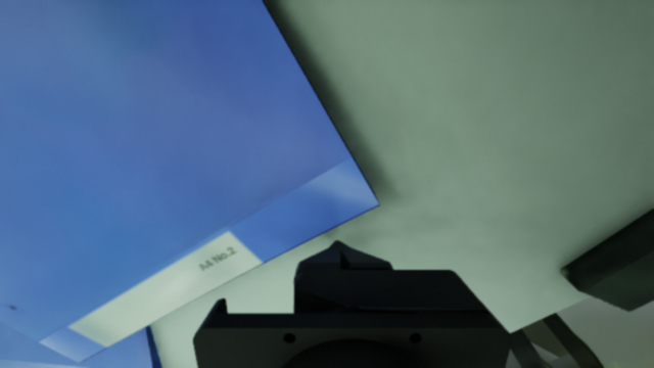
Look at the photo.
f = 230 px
[request] Give me the range from the camera to the surface at 132,288. Use centimeters. Reply in plain English.
[reply] Estimated at 16.9cm.
[request] Tell me how far into the scene the surface at 609,128 sits, measured from the camera. Use centimeters. Reply in plain English.
[reply] Approximately 13.8cm.
[request] How far off is the surface at 77,279 from whoever took this picture, in centimeters? Reply in plain English.
[reply] The camera is 16.3cm from the surface at 77,279.
[request] What is the distance between the camera and the surface at 47,243, in centimeters? Reply in plain English.
[reply] Roughly 15.0cm from the viewpoint.
[request] The surface at 295,323 further away than the surface at 43,366?
[reply] nope
